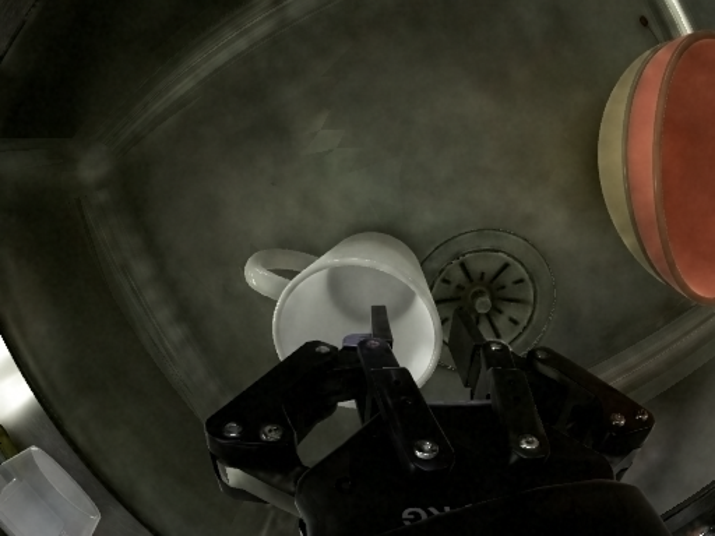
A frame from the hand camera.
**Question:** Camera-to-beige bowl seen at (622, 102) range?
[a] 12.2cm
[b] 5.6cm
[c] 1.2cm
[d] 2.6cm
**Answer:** a

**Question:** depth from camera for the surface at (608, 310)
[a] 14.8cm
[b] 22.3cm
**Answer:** b

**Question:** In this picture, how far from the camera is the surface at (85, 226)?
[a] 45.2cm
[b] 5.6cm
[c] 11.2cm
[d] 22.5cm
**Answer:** d

